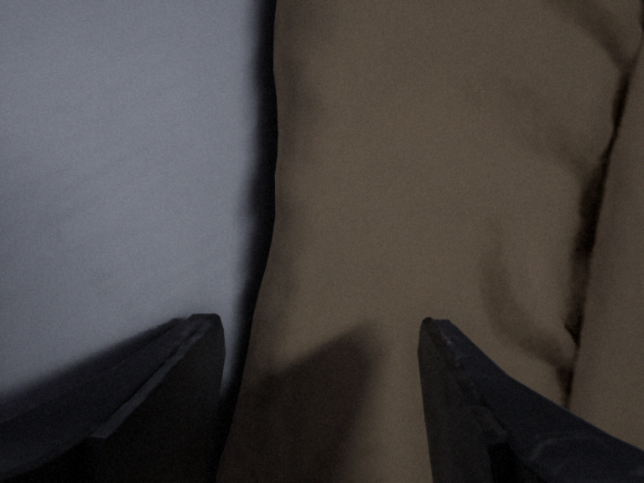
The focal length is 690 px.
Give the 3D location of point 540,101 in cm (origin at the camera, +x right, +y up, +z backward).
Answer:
(5.8, 3.7, -18.5)

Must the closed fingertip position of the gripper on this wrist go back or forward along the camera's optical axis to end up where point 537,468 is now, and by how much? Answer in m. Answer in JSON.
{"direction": "back", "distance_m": 0.069}

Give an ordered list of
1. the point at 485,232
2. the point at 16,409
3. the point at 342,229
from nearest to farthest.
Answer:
the point at 16,409 < the point at 342,229 < the point at 485,232

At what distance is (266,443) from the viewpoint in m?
0.15

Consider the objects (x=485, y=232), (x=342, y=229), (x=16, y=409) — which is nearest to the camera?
(x=16, y=409)

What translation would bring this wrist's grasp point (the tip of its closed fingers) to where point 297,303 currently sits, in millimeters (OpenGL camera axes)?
(-4, 1, -8)

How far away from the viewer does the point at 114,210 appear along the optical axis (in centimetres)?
13.8

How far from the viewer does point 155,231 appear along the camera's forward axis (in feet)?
0.47

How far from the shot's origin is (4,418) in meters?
0.12

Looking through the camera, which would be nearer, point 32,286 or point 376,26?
point 32,286

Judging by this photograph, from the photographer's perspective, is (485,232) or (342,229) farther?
(485,232)

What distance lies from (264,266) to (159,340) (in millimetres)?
45

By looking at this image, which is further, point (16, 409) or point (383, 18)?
point (383, 18)

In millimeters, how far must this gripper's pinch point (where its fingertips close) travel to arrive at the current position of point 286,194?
26

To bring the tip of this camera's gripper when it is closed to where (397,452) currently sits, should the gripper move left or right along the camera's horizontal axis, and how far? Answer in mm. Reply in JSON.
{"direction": "right", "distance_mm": 19}

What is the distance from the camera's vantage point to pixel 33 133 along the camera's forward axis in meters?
0.13

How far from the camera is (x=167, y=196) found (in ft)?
0.48

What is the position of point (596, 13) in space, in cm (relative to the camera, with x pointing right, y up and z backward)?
(7.8, 6.4, -19.5)

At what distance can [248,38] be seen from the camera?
16.0 cm

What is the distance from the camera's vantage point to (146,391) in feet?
0.32

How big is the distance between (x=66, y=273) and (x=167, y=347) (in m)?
0.03

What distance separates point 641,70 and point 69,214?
0.16m

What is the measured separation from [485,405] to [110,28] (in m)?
0.10

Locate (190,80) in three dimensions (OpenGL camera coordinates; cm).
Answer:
(-2.8, 3.5, -15.0)

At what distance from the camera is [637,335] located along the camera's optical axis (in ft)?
0.61

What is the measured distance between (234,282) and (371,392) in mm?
41

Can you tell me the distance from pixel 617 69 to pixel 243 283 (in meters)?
0.12
